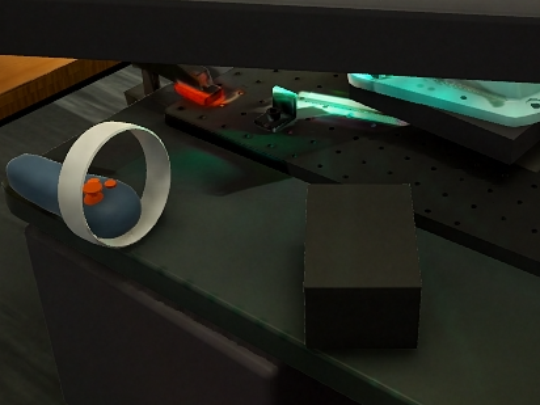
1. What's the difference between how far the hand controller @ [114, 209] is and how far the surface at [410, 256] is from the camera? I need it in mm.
97 mm
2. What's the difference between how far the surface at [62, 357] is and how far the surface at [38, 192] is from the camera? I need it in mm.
116 mm
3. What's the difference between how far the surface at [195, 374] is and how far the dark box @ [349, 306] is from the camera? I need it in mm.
109 mm
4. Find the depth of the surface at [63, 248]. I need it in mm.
764 mm
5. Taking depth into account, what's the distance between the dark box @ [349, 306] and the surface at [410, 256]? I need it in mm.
52 mm
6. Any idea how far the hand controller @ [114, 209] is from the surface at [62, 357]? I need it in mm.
209 mm
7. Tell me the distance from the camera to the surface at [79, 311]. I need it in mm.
790 mm
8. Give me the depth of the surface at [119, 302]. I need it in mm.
735 mm
